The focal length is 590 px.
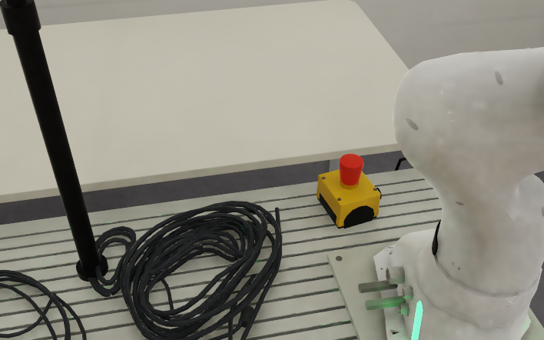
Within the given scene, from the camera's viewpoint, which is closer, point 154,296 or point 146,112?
point 154,296

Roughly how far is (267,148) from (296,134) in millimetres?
64

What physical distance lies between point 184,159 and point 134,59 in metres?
0.369

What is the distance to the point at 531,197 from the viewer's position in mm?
562

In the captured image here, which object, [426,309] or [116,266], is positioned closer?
[426,309]

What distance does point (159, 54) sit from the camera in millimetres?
1244

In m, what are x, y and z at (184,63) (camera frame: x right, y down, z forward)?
(-0.181, -0.221, 1.213)

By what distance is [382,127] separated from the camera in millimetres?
1036

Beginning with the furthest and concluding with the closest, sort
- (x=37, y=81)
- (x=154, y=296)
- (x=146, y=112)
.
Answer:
(x=146, y=112), (x=154, y=296), (x=37, y=81)

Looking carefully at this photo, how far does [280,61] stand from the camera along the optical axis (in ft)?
3.996

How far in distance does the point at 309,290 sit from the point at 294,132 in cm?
30.9

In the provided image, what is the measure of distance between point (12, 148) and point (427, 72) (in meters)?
0.757

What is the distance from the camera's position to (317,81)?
1.158 meters

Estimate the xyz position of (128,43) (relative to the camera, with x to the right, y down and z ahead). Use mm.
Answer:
(-315, -278, 1282)

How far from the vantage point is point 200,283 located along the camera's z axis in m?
0.832

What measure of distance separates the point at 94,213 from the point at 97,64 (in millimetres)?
403

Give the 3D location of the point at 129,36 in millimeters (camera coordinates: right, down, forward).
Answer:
(-319, -299, 1308)

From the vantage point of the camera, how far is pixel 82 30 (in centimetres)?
133.1

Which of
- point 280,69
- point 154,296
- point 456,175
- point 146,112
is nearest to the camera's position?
point 456,175

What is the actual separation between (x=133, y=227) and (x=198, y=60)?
448mm

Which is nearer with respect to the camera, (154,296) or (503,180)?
(503,180)

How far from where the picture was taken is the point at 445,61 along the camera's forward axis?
1.634 ft

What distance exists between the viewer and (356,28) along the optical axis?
1340mm
